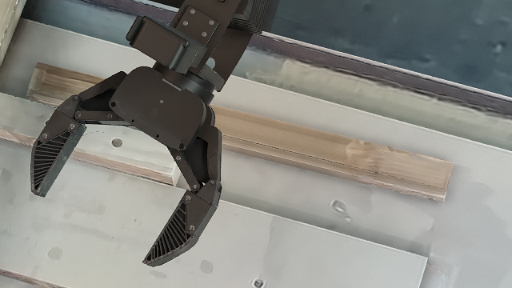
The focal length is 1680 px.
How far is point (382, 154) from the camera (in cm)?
161.7
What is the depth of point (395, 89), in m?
1.68
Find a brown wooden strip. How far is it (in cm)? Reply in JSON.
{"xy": [290, 151], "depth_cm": 162.2}
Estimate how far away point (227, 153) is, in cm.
164.0
